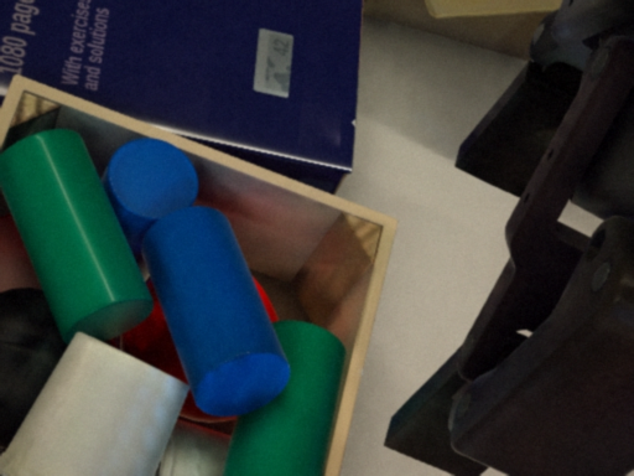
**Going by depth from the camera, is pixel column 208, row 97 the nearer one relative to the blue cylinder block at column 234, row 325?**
nope

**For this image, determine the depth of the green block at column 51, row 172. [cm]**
45.1

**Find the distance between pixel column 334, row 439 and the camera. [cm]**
45.1

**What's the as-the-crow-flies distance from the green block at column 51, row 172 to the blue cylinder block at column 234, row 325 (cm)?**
7.4

